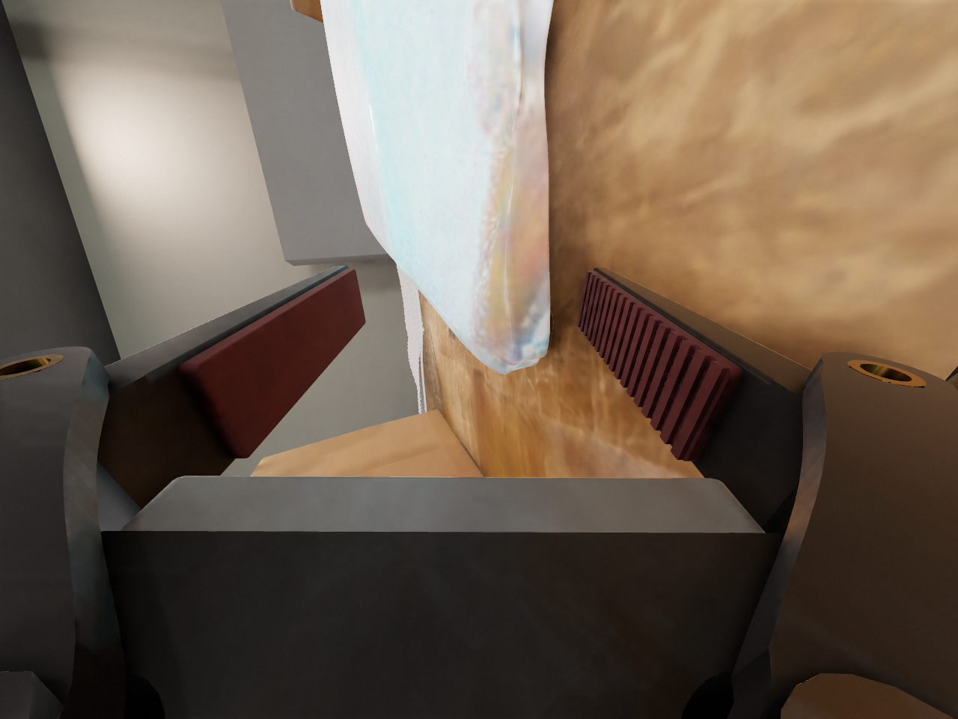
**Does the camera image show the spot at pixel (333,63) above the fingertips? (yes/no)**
Yes.

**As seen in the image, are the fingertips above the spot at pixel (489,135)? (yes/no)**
No.

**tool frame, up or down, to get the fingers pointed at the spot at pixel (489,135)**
The gripper should go up.

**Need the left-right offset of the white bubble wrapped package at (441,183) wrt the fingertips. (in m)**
About 0.013 m left, I think.

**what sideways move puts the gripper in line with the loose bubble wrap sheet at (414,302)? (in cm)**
Estimate: 10.5 cm left.

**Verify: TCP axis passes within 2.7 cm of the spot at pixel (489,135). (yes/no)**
no

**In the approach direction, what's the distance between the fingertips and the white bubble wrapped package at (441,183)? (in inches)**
0.8 in ahead.

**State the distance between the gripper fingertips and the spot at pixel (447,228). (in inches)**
Around 1.1 in to the spot at pixel (447,228).

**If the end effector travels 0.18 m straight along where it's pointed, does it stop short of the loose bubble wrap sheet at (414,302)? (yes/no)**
yes

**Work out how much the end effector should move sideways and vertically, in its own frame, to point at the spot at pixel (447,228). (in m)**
You'd move 0.011 m left and 0.022 m up.

